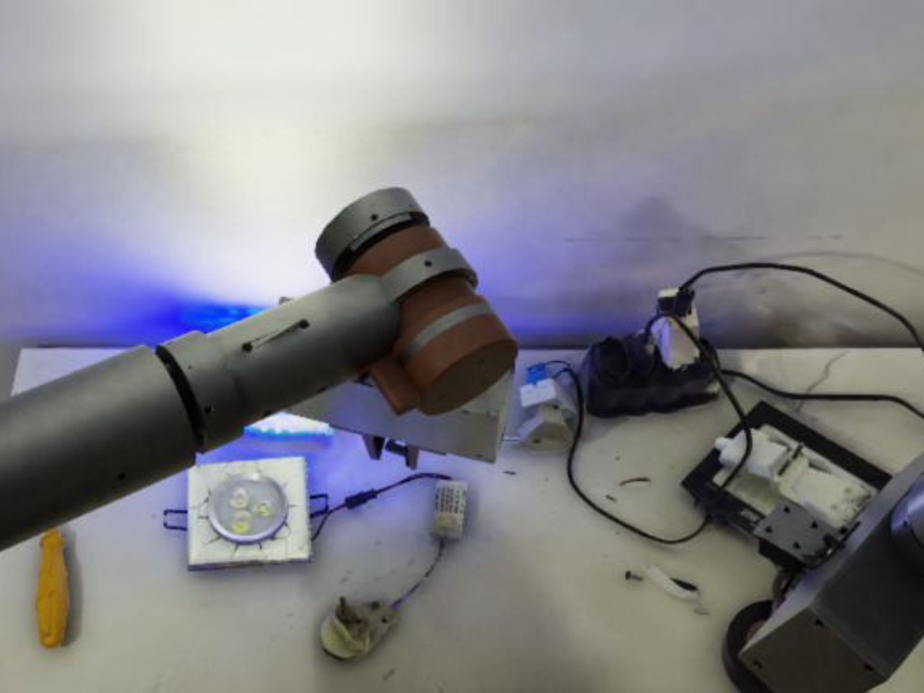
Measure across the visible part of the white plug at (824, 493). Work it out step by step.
True span ≈ 5.7 cm
Opposite edges: (781, 462), (854, 516)
Span in pixels = √((854 − 781)² + (516 − 462)²) = 91 px
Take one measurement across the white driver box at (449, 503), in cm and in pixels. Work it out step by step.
True span ≈ 3.9 cm
Opposite edges: (445, 535), (452, 481)
Span in pixels = √((452 − 445)² + (535 − 481)²) = 54 px
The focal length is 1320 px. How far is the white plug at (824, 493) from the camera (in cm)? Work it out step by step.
Distance from the camera = focal length × true span ÷ span in pixels = 1320 × 5.7 ÷ 91 = 82.7 cm
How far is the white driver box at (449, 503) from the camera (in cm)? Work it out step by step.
Distance from the camera = focal length × true span ÷ span in pixels = 1320 × 3.9 ÷ 54 = 95.3 cm
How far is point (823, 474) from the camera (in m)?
0.886
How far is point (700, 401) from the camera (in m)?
0.969
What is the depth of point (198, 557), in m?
0.893
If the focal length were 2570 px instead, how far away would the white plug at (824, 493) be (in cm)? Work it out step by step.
Distance from the camera = focal length × true span ÷ span in pixels = 2570 × 5.7 ÷ 91 = 161.0 cm
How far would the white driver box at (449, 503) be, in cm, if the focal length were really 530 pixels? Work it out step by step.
Distance from the camera = focal length × true span ÷ span in pixels = 530 × 3.9 ÷ 54 = 38.3 cm
